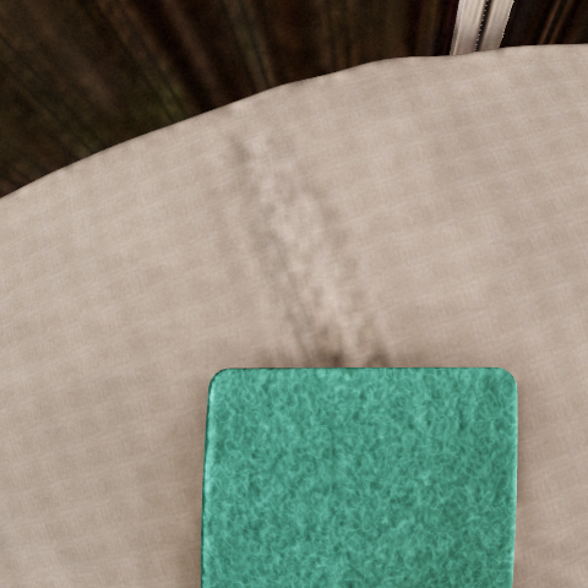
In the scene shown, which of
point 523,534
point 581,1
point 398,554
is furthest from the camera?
point 581,1

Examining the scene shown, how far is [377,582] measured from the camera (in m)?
0.080

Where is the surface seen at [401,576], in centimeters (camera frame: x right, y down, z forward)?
(1.8, 5.0, 8.0)

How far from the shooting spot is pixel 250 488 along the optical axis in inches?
3.46

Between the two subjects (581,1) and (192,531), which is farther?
(581,1)

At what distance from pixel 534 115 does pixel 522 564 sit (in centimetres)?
11.9

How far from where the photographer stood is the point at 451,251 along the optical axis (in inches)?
4.77

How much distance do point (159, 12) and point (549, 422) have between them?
38.5 centimetres

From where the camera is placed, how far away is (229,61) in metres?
0.432

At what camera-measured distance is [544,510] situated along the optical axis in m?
0.103

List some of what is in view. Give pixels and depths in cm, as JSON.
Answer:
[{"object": "scouring sponge", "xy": [386, 494], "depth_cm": 8.4}]

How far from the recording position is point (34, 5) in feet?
0.965

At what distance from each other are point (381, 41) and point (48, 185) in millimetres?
418

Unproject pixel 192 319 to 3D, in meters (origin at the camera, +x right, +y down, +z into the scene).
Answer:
(-0.025, 0.006, 0.127)

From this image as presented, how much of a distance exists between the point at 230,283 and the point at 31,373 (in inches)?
2.50

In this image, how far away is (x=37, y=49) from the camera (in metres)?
0.333

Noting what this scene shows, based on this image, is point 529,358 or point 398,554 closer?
point 398,554

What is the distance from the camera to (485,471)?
0.082 m
